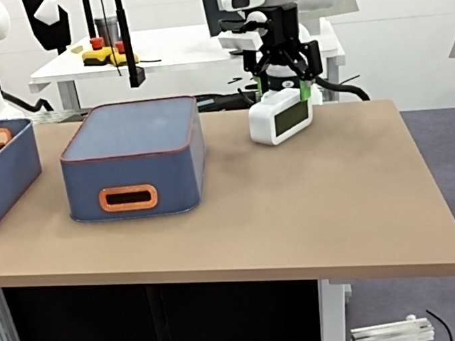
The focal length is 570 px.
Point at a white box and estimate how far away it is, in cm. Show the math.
Position in the image: (275, 116)
Edges: (270, 96), (290, 135)
Apparent span = √((290 - 270)² + (135 - 96)²) = 44 px
Real span ≈ 7.9 cm
Depth = focal length × real span / apparent span = 570 × 7.9 / 44 = 102.3 cm
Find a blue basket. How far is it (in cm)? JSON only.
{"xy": [117, 134], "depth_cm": 87.7}
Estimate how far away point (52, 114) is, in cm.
185.5
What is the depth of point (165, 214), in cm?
81.4
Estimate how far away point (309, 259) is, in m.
0.675
